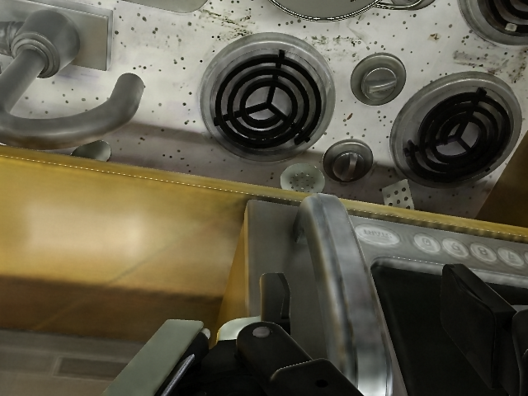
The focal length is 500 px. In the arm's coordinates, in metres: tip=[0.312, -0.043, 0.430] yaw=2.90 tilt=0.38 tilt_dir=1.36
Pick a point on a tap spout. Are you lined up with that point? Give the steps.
Tap spout: pixel (53, 128)
Going straight down, the gripper lands at: (285, 7)
Offset right in the image ≈ -0.152 m
Offset up in the image ≈ -0.011 m
Image right, in the arm's axes = (cos(yaw), sin(yaw)) = (cos(2.90), sin(2.90)) = (-0.971, 0.239)
Image up, in the arm's axes = (-sin(yaw), cos(yaw)) = (-0.239, -0.971)
Move = offset right × image right + offset up × image up = -0.152 × (-0.971, 0.239) + (-0.011) × (-0.239, -0.971) = (0.150, -0.026) m
New position = tip + move = (0.312, -0.043) + (0.150, -0.026) = (0.462, -0.069) m
Length of the move = √(0.150² + (-0.026)²) = 0.152 m
Lined up (within 0.02 m)? 0.152 ≥ 0.02, so no
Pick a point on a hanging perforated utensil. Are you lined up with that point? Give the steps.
Hanging perforated utensil: pixel (401, 195)
Going straight down, the gripper lands at: (285, 7)
Offset right in the image ≈ 0.104 m
Offset up in the image ≈ -0.159 m
Image right, in the arm's axes = (cos(yaw), sin(yaw)) = (cos(2.90), sin(2.90)) = (-0.971, 0.239)
Image up, in the arm's axes = (-sin(yaw), cos(yaw)) = (-0.239, -0.971)
Move = offset right × image right + offset up × image up = 0.104 × (-0.971, 0.239) + (-0.159) × (-0.239, -0.971) = (-0.063, 0.179) m
New position = tip + move = (0.312, -0.043) + (-0.063, 0.179) = (0.249, 0.136) m
Length of the move = √((-0.063)² + 0.179²) = 0.190 m
Lined up (within 0.02 m)? 0.190 ≥ 0.02, so no
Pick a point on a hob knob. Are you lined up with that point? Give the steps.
Hob knob: pixel (375, 85)
Going straight down, the gripper lands at: (285, 7)
Offset right in the image ≈ 0.084 m
Offset up in the image ≈ -0.070 m
Image right, in the arm's axes = (cos(yaw), sin(yaw)) = (cos(2.90), sin(2.90)) = (-0.971, 0.239)
Image up, in the arm's axes = (-sin(yaw), cos(yaw)) = (-0.239, -0.971)
Move = offset right × image right + offset up × image up = 0.084 × (-0.971, 0.239) + (-0.070) × (-0.239, -0.971) = (-0.065, 0.088) m
New position = tip + move = (0.312, -0.043) + (-0.065, 0.088) = (0.247, 0.045) m
Length of the move = √((-0.065)² + 0.088²) = 0.109 m
Lined up (within 0.02 m)? 0.109 ≥ 0.02, so no
